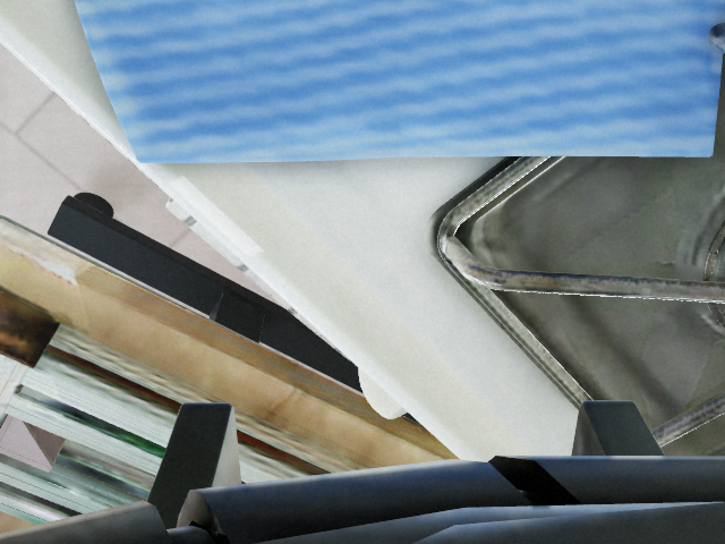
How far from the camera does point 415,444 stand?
0.459 metres

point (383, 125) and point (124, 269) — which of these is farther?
point (124, 269)

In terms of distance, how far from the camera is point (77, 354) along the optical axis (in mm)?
403

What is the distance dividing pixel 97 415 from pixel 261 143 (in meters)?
0.231

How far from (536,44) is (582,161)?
6.1 centimetres

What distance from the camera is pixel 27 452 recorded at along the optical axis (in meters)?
0.412

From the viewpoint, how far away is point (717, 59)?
0.217 metres

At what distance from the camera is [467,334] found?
0.277 meters

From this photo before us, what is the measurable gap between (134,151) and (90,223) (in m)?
1.006

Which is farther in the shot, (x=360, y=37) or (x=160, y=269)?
(x=160, y=269)

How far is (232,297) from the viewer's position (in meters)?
1.228

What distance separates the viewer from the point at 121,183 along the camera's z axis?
122.9 cm

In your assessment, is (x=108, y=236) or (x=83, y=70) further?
(x=108, y=236)

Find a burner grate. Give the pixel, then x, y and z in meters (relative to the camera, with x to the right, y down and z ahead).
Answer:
(693, 290), at (0.104, 0.006, 0.230)

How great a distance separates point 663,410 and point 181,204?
22.7 cm

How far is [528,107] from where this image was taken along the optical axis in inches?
8.97

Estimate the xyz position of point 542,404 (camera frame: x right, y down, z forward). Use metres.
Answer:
(0.073, 0.054, 0.296)

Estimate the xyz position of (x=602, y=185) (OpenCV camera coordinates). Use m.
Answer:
(0.089, -0.032, 0.271)
